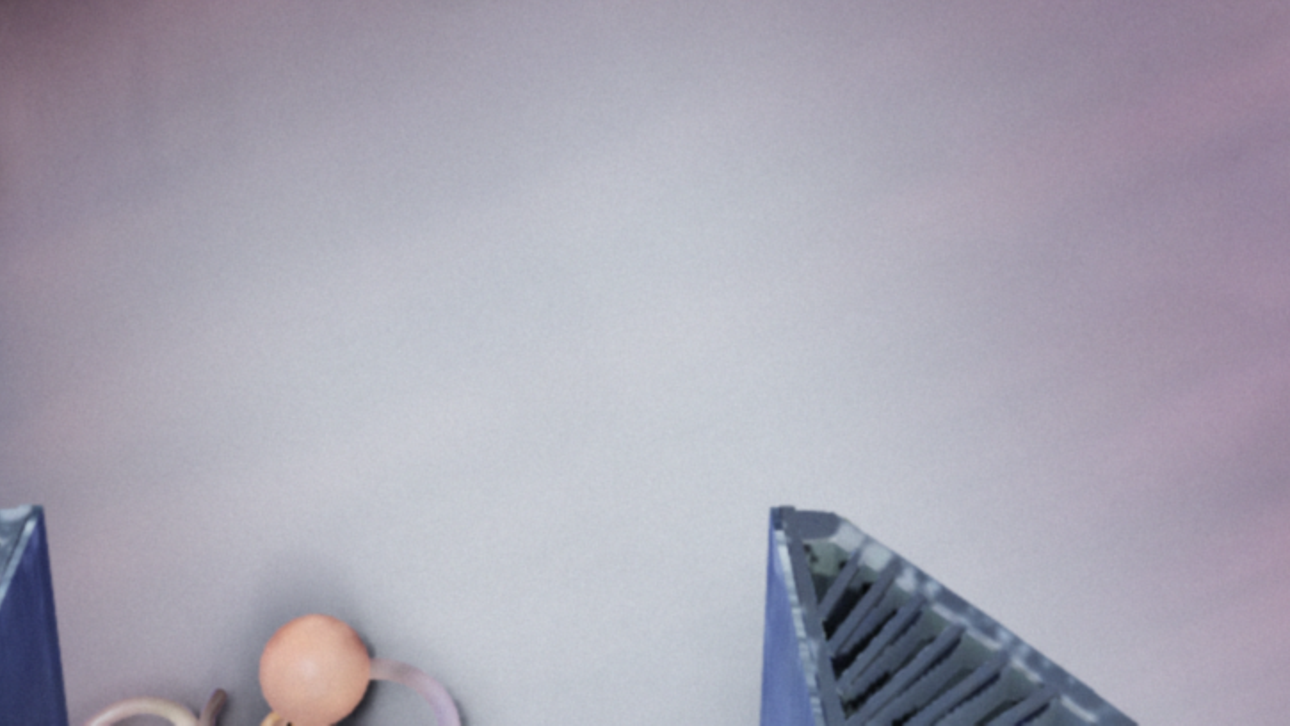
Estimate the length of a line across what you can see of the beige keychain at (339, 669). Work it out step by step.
True size ≈ 2.3 cm
Edge pixels: (259, 669), (421, 669)
Apparent size = 421 - 259 = 162 px
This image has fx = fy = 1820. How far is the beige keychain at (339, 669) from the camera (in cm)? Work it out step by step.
Distance = focal length · true size / apparent size = 1820 · 2.3 / 162 = 25.8 cm
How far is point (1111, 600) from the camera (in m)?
0.261
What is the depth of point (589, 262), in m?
0.279
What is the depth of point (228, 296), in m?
0.283
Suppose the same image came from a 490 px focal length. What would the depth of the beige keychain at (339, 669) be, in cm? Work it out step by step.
Distance = focal length · true size / apparent size = 490 · 2.3 / 162 = 7.0 cm
